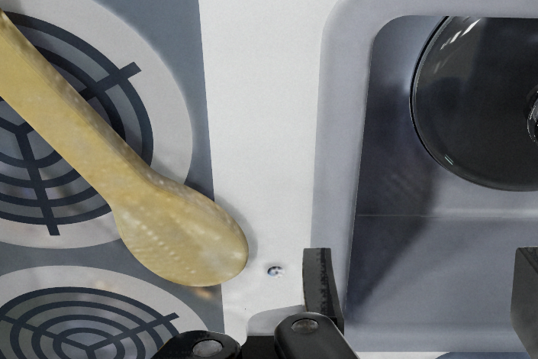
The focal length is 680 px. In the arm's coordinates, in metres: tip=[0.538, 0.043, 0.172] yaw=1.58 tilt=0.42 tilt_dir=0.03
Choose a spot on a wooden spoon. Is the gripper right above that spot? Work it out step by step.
Wooden spoon: pixel (149, 218)
Spot straight below the gripper: (366, 6)
Error right in the picture: about -0.084 m
Error up in the picture: about -0.041 m
Picture right, in the arm's axes = (cos(yaw), sin(yaw)) = (cos(1.58), sin(1.58)) = (-0.009, 1.000)
Picture up, in the arm's axes = (-sin(yaw), cos(yaw)) = (-1.000, -0.009)
Move = error right * picture right + error up * picture up = -0.084 * (-0.009, 1.000) + (-0.041) * (-1.000, -0.009) = (0.042, -0.084) m
New position = tip + move = (0.538, 0.043) + (0.042, -0.084) = (0.580, -0.041) m
Length of the move = sqrt(0.042^2 + (-0.084)^2) = 0.094 m
Lined up (within 0.02 m)? 0.094 >= 0.02, so no
